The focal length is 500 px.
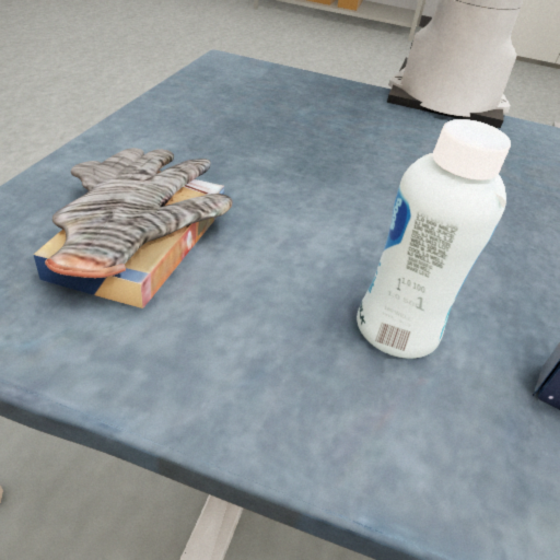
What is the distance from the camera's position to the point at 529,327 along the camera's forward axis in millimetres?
424

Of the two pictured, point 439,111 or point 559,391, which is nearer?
point 559,391

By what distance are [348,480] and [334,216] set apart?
286 millimetres

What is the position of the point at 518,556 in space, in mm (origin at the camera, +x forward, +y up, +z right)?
(282, -155, 134)

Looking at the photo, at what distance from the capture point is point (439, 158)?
300 mm

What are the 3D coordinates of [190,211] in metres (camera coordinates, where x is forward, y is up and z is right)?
(0.432, 0.059, -0.077)

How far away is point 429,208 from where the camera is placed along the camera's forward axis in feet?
0.988

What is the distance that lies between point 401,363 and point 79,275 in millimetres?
246

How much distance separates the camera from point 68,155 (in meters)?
0.552

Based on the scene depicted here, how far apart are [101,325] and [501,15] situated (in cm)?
64.3

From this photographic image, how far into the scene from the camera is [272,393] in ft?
1.136

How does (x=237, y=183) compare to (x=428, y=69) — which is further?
(x=428, y=69)

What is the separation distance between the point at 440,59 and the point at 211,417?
62.2 cm

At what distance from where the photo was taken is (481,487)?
1.019 feet

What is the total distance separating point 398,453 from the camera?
0.322 m

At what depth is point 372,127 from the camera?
0.696 metres

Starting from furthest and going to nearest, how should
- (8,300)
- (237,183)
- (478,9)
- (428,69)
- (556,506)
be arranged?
1. (428,69)
2. (478,9)
3. (237,183)
4. (8,300)
5. (556,506)
